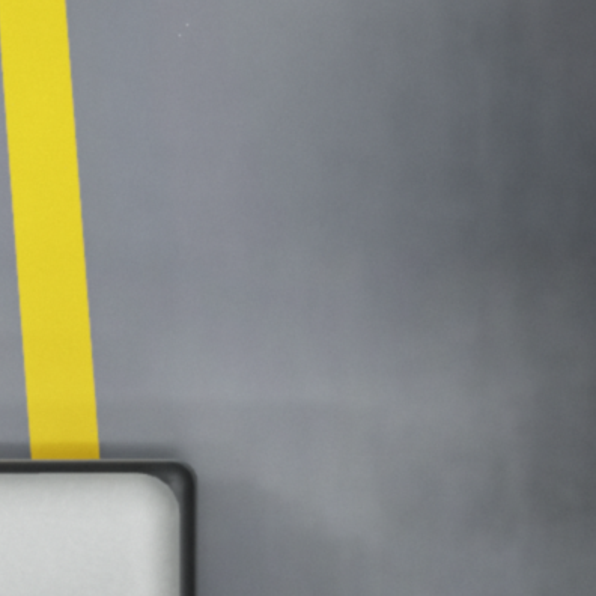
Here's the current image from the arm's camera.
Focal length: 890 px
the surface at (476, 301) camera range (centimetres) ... 98.4
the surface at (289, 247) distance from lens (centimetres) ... 99.4
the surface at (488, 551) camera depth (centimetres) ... 95.6
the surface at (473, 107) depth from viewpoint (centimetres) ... 100.5
